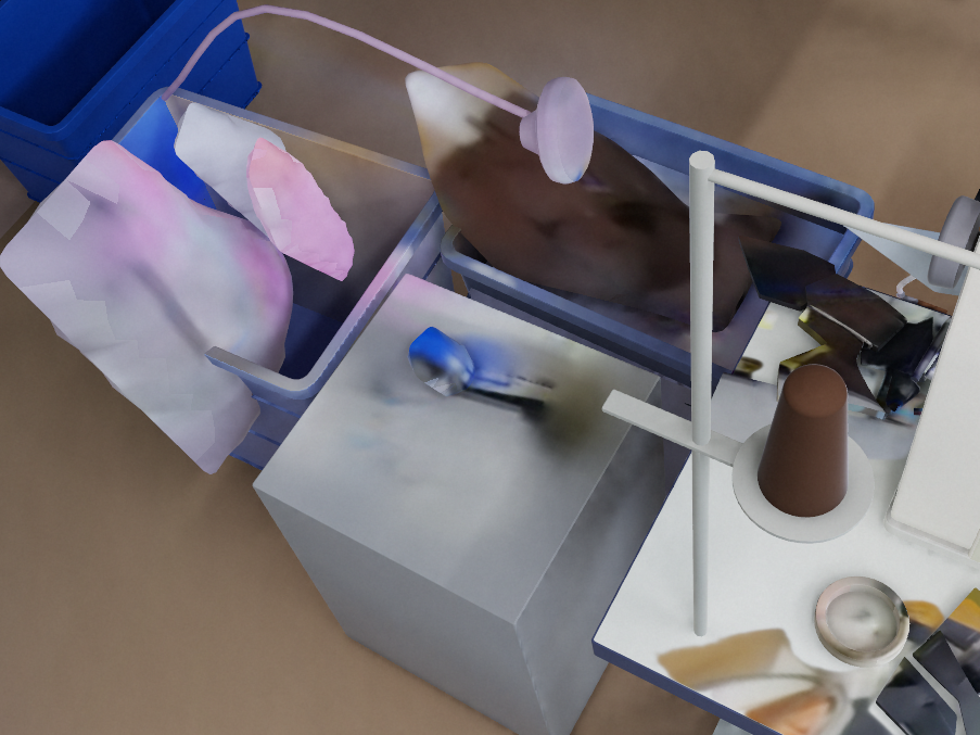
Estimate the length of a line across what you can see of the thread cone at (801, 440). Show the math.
True span ≈ 5.5 cm
Edges: (766, 440), (848, 440)
Span in the image = 848 − 766 = 82 px
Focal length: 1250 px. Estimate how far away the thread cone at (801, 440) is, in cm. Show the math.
Depth = focal length × true span ÷ span in the image = 1250 × 5.5 ÷ 82 = 83.8 cm
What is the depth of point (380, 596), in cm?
175.3
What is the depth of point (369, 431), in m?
1.68
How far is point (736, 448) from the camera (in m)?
0.94
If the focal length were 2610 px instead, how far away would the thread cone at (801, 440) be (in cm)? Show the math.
Depth = focal length × true span ÷ span in the image = 2610 × 5.5 ÷ 82 = 175.1 cm
